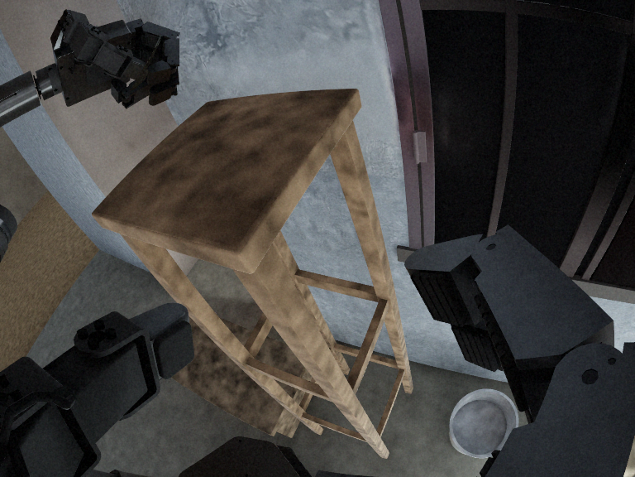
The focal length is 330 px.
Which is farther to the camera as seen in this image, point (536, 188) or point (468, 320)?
point (536, 188)

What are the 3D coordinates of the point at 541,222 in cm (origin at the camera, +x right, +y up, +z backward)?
(50.5, 3.6, -61.6)

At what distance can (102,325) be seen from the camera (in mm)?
89

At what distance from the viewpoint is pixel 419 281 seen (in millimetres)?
98

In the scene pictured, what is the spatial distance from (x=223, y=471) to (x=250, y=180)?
120.7cm

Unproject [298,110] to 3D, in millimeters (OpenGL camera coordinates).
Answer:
(-24, 158, -384)

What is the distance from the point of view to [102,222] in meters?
0.36

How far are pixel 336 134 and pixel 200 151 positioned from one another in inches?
6.67

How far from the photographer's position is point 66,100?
0.32 meters

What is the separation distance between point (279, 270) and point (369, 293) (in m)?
0.47

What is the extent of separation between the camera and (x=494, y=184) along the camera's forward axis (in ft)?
2.01

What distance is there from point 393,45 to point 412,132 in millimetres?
182

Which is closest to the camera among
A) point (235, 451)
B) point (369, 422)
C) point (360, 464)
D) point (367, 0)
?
point (367, 0)

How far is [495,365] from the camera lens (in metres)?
0.10

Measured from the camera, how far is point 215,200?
0.30m

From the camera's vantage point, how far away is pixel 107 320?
0.308 ft

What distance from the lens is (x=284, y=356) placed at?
1297 mm

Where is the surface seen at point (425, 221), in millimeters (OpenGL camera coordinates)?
(265, 42, -772)

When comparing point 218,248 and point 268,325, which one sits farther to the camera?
point 268,325

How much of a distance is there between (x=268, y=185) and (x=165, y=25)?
25.21 inches

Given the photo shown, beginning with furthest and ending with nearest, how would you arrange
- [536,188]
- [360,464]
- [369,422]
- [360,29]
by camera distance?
1. [360,464]
2. [369,422]
3. [536,188]
4. [360,29]

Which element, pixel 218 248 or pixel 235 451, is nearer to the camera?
pixel 218 248

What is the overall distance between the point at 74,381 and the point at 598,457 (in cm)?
11.8
